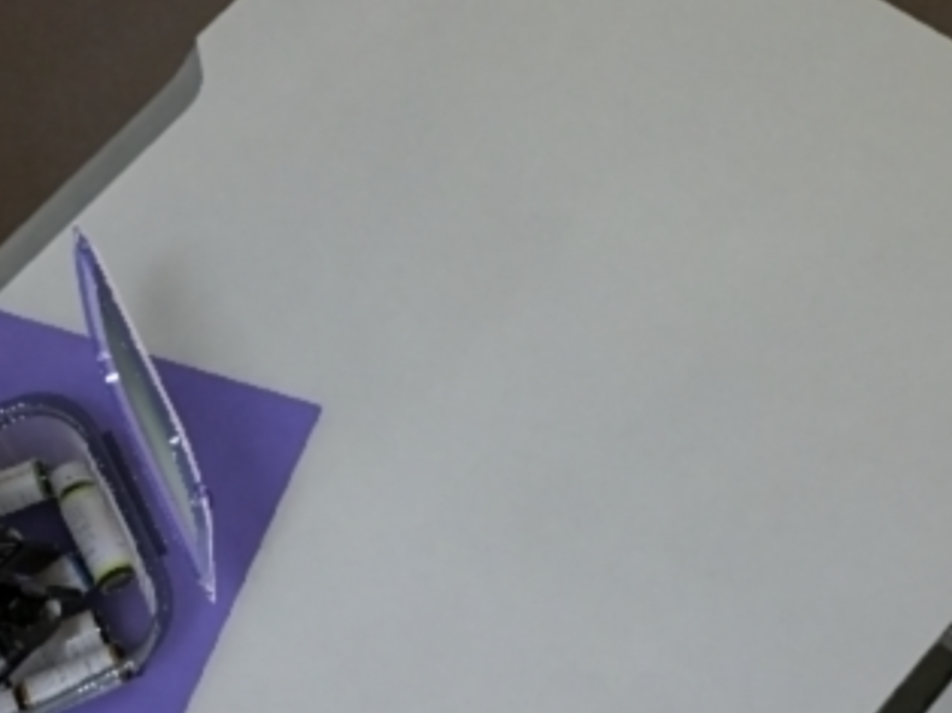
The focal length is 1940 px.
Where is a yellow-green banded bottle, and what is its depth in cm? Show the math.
Location: (86, 499)
Edges: (61, 464), (120, 588)
Size in the image = √((120 - 61)² + (588 - 464)²) = 137 px
Real size ≈ 8.1 cm
Depth = focal length × real size / size in the image = 1940 × 8.1 / 137 = 114.7 cm
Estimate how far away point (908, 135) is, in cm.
116.4
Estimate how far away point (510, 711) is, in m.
1.05
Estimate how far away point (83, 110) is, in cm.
215.8
